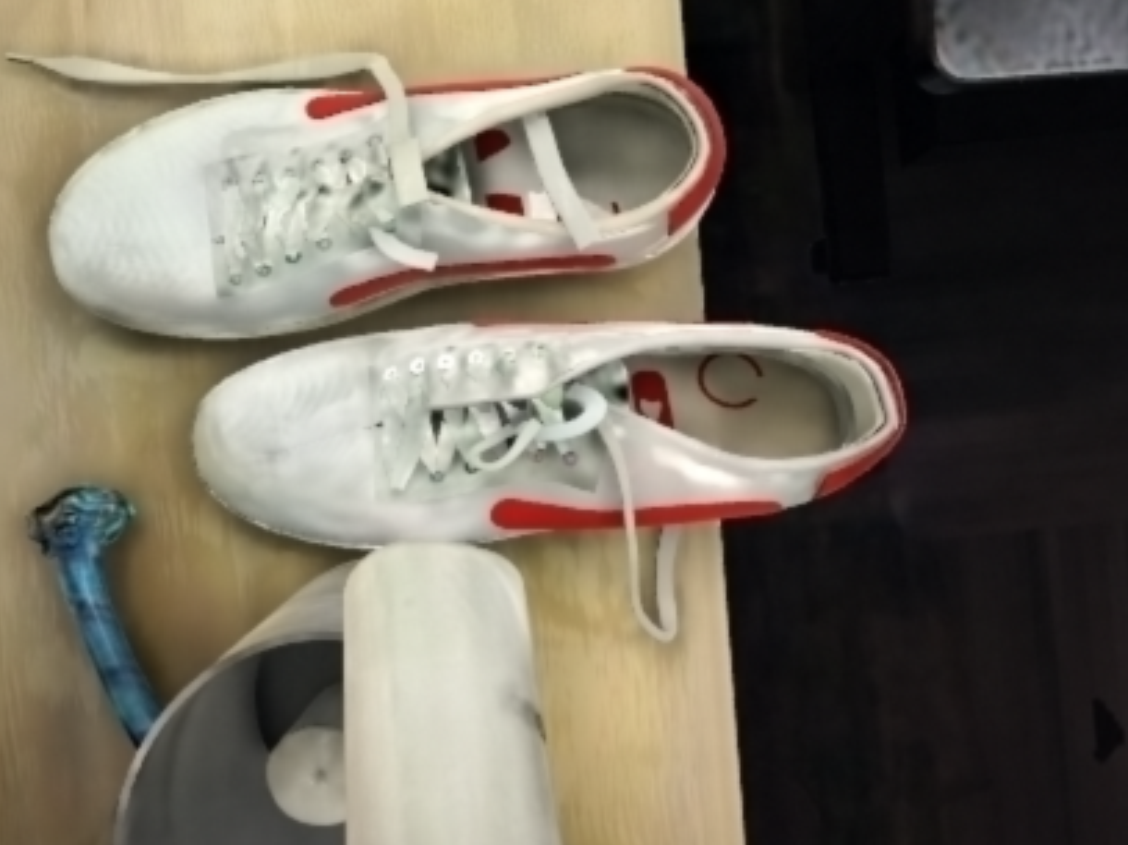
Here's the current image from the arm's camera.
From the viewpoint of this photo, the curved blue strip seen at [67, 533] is 0.367 m away.
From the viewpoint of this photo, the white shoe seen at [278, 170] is 0.344 m away.
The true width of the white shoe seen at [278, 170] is 0.072 m.
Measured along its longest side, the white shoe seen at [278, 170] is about 0.229 m.
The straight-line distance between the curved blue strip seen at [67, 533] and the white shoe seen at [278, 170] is 0.151 m.
